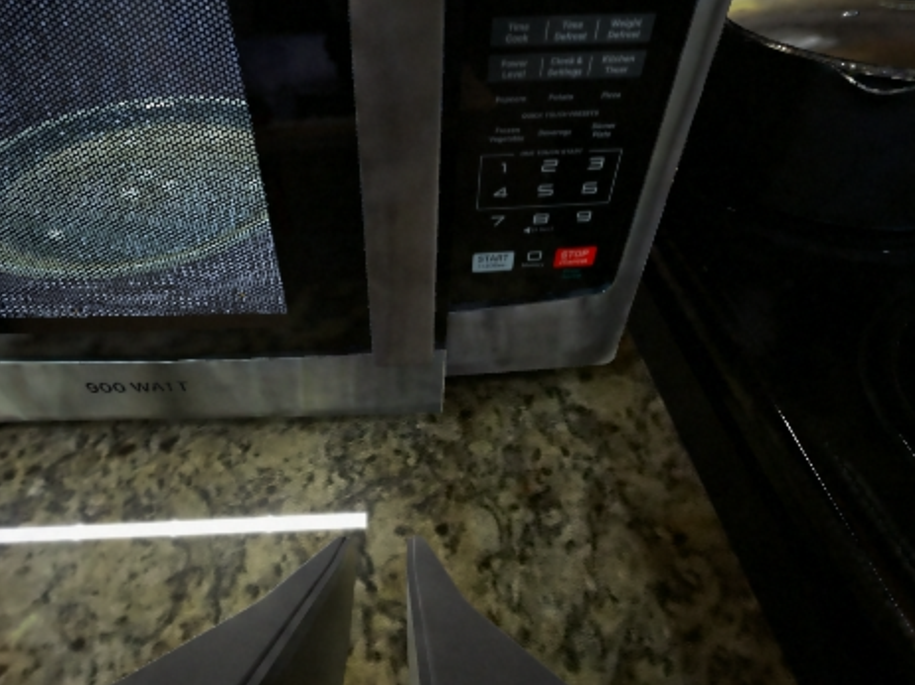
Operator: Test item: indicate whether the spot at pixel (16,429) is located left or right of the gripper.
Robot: Left.
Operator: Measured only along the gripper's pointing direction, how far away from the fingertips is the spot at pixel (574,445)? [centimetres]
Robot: Approximately 16.7 cm.
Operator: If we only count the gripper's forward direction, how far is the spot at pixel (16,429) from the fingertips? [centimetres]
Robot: Approximately 17.9 cm.
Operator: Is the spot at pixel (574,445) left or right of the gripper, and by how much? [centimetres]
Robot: 9.5 cm right.
